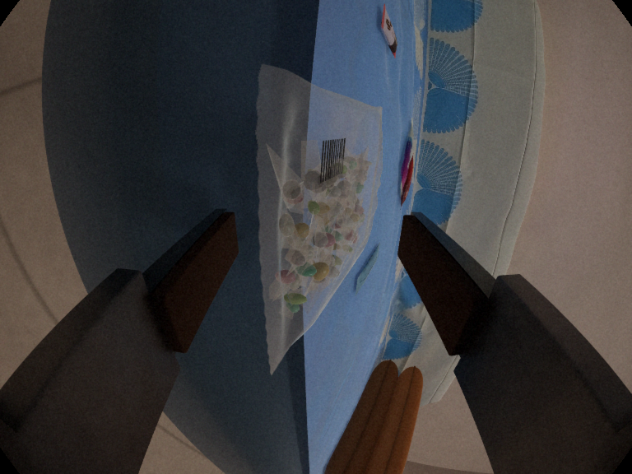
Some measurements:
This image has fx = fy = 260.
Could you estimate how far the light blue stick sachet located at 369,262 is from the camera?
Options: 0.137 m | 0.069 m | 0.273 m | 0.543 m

0.273 m

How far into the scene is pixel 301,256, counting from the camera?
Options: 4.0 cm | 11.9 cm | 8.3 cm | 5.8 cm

8.3 cm

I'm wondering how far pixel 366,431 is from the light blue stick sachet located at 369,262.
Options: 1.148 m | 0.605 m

0.605 m

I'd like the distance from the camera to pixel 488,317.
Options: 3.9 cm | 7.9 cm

3.9 cm

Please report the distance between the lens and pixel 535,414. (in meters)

0.021 m

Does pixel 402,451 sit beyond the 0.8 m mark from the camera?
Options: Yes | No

No

